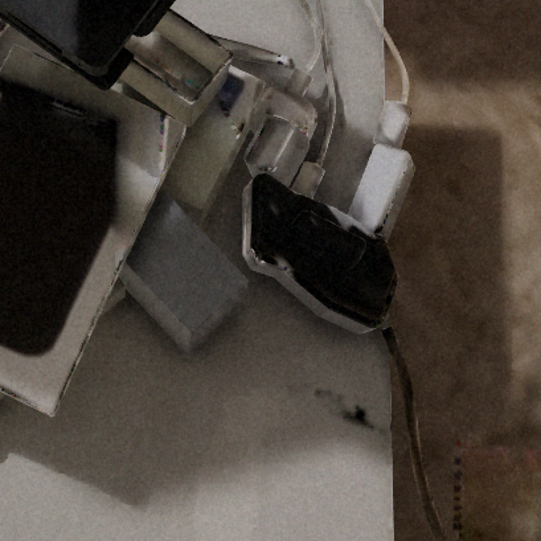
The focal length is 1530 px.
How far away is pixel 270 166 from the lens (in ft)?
2.524

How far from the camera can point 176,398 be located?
0.787 meters

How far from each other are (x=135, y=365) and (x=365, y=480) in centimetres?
13.3

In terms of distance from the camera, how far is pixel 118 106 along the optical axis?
71.0 cm

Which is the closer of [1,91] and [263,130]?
[1,91]

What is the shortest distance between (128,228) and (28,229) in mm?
45

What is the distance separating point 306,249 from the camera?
76.5 centimetres

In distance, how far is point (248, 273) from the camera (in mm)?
802

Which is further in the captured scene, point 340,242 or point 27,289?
point 340,242

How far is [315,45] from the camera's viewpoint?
2.641 ft

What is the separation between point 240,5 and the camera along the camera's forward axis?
0.826 meters

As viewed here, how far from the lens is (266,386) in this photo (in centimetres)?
79.2

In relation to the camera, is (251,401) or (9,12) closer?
(9,12)

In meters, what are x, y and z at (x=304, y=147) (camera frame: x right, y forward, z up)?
(0.018, 0.792, 0.063)

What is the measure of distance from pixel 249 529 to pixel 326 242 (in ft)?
0.501

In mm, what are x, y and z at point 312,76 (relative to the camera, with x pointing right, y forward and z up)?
(23, 823, 104)

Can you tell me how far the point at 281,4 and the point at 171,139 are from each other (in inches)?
6.07
